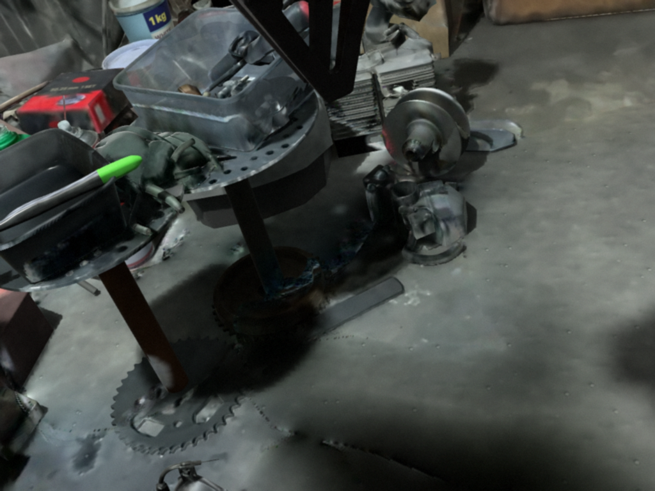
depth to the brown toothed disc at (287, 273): 89.6 cm
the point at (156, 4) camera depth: 141.7 cm
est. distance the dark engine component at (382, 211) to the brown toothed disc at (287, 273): 14.7 cm
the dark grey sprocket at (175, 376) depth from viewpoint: 78.2 cm
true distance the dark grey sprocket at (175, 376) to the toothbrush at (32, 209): 28.8 cm
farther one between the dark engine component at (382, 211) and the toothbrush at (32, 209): The dark engine component
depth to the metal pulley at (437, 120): 93.6 cm
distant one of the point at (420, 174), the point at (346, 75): The point at (420, 174)
